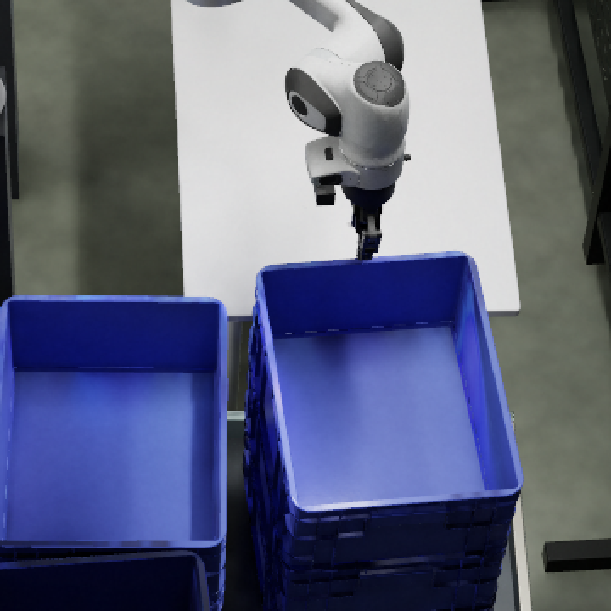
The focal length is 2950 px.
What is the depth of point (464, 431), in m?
4.216
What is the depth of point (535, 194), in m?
5.505
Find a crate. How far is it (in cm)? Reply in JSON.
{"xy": [409, 457], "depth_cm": 419.0}
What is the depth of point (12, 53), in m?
5.170
